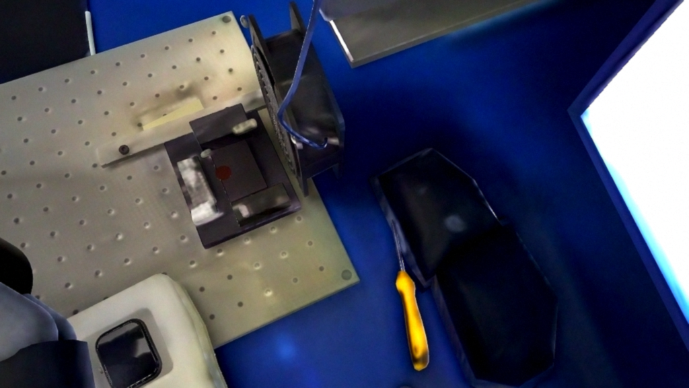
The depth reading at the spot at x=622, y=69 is 39.8 centimeters.
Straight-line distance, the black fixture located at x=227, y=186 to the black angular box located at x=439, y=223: 19.3 centimeters.
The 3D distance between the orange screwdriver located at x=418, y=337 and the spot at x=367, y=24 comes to 33.7 centimeters.
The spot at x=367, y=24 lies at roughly 59.1 centimeters from the camera.
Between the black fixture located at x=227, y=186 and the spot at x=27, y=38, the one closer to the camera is the black fixture located at x=227, y=186.
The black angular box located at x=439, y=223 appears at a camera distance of 48.3 centimeters.
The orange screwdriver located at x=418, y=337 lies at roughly 45.4 centimeters from the camera.
